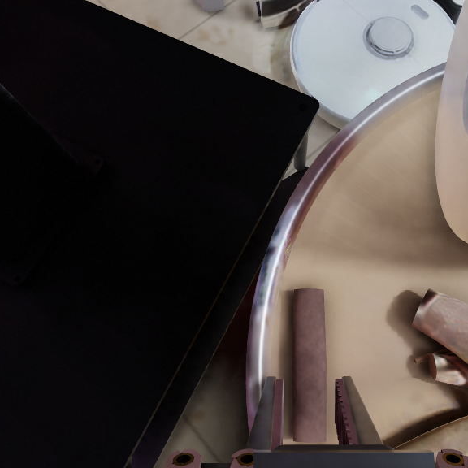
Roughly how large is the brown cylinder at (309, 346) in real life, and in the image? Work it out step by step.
Physical span ≈ 7.4 cm
Opposite edges: (309, 288), (309, 442)
Span in the image = 442 - 288 = 154 px
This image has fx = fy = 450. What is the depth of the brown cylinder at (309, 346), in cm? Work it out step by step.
Distance = focal length * physical span / span in the image = 450 * 7.4 / 154 = 21.6 cm
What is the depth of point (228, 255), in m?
0.52
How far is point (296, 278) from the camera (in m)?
0.25
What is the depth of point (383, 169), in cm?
26.8
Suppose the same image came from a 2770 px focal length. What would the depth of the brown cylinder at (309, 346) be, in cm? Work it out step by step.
Distance = focal length * physical span / span in the image = 2770 * 7.4 / 154 = 133.1 cm
